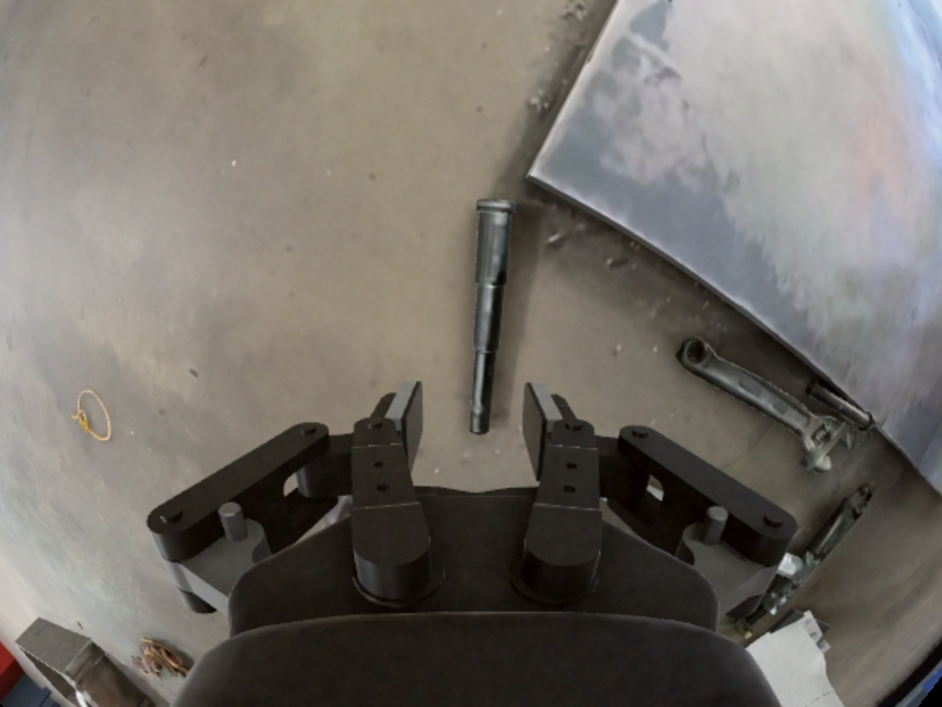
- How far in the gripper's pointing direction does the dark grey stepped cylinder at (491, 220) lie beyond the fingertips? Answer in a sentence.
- In the pointing direction, the distance still to close between the jaws and the dark grey stepped cylinder at (491, 220) is 11.4cm.
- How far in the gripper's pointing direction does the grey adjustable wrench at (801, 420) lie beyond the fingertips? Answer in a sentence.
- In the pointing direction, the distance still to close between the jaws and the grey adjustable wrench at (801, 420) is 12.3cm.
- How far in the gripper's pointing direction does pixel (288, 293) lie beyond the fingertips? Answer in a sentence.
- In the pointing direction, the distance still to close between the jaws and pixel (288, 293) is 13.8cm.
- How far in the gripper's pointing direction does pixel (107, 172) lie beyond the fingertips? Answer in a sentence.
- In the pointing direction, the distance still to close between the jaws and pixel (107, 172) is 14.2cm.
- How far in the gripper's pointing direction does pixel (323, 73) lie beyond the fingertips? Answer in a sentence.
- In the pointing direction, the distance still to close between the jaws and pixel (323, 73) is 14.0cm.
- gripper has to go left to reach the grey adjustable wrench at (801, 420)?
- no
